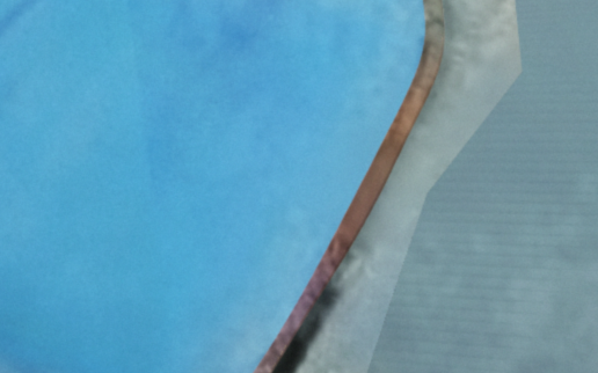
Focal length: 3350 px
What distance separates pixel (44,50) from the camera? Answer: 5.0 feet
What depth does the camera see pixel (214,180) at? Answer: 4.8 feet
I'm wondering how far pixel (416,107) is from pixel (214,180). Answer: 0.3 feet
From where this photo was taken, how far away is pixel (437,328)? Answer: 4.6 feet
